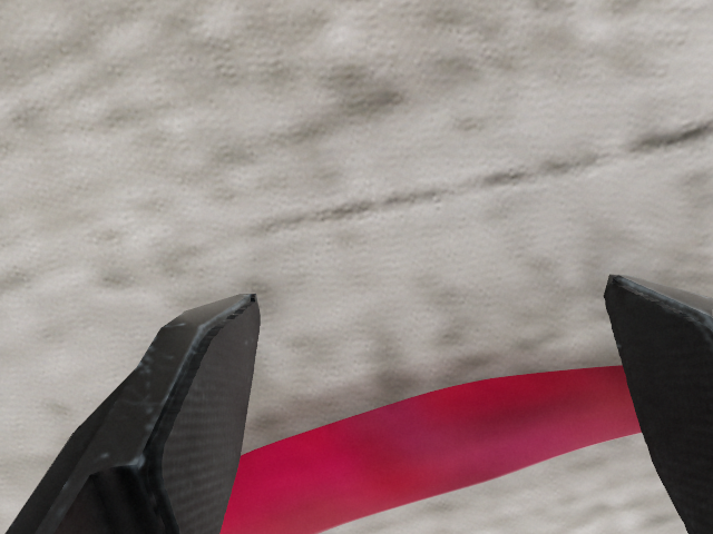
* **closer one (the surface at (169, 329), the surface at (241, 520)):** The surface at (169, 329).
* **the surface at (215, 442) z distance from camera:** 0.076m.
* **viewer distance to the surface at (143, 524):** 0.060m.
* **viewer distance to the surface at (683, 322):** 0.075m.
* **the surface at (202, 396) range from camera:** 0.071m.
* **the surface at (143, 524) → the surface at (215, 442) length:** 0.017m.
